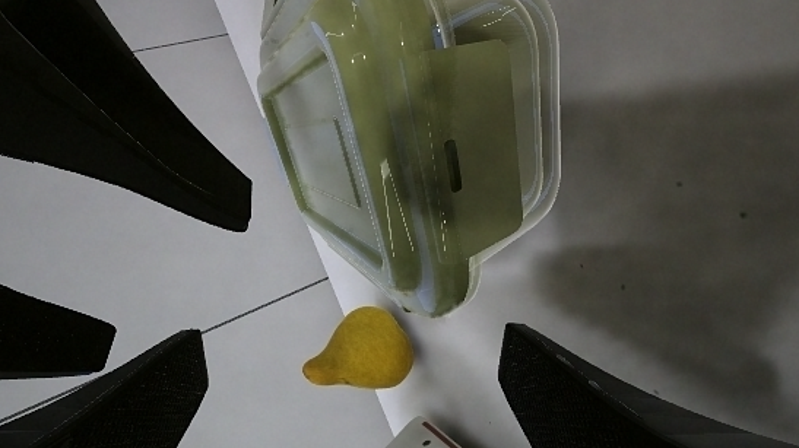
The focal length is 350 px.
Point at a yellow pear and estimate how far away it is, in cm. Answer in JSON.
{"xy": [370, 356], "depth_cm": 28.3}
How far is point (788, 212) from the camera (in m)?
0.069
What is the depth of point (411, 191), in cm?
7.7
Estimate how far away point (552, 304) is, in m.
0.135
